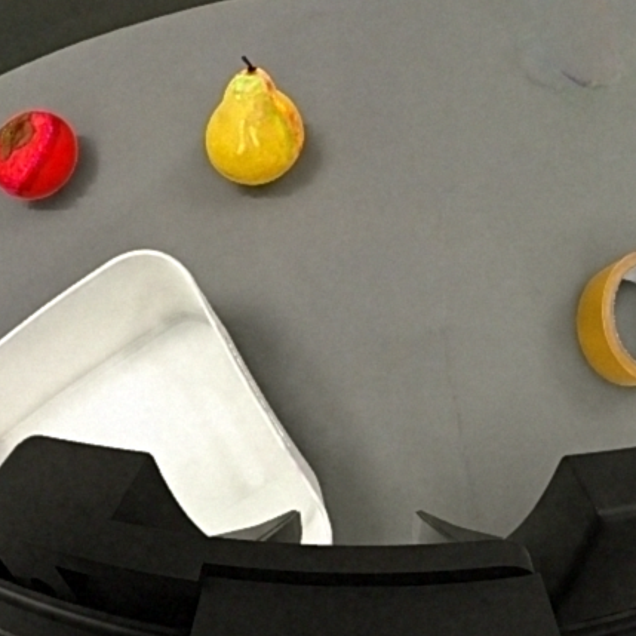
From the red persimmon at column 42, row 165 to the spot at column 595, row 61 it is 518 millimeters.
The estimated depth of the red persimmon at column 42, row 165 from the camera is 321 millimeters.
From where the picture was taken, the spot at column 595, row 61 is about 359 millimeters away.
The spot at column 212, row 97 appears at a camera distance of 376 millimeters.
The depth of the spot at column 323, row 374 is 324 millimeters.
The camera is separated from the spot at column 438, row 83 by 362 millimeters.
